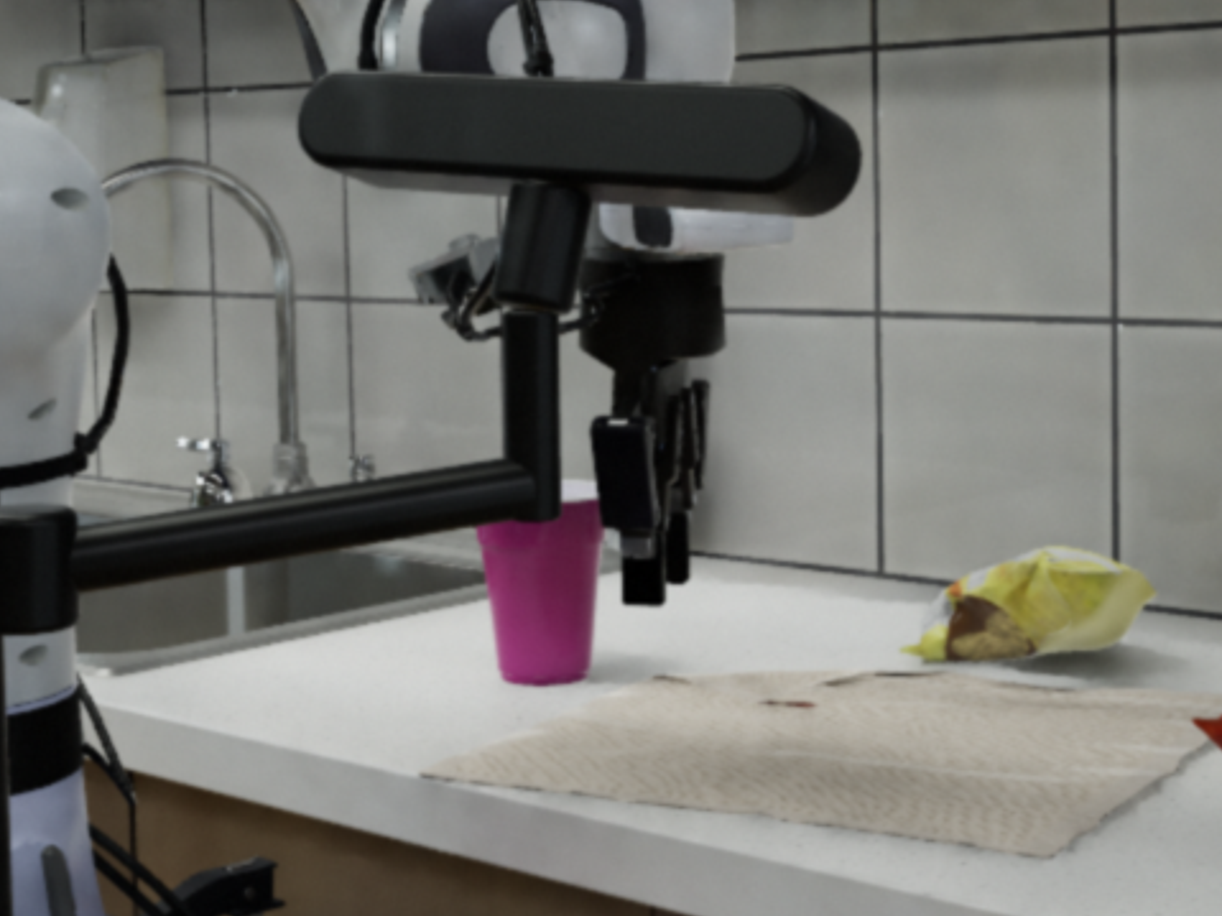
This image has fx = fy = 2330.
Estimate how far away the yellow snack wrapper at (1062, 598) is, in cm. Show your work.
Real size ≈ 14.4 cm
Edge pixels: (923, 616), (1152, 588)
Apparent size = √((1152 - 923)² + (616 - 588)²) = 231 px
Distance = focal length × real size / apparent size = 2330 × 14.4 / 231 = 145.2 cm
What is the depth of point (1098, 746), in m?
1.25
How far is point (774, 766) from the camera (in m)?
1.22
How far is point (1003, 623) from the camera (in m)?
1.45
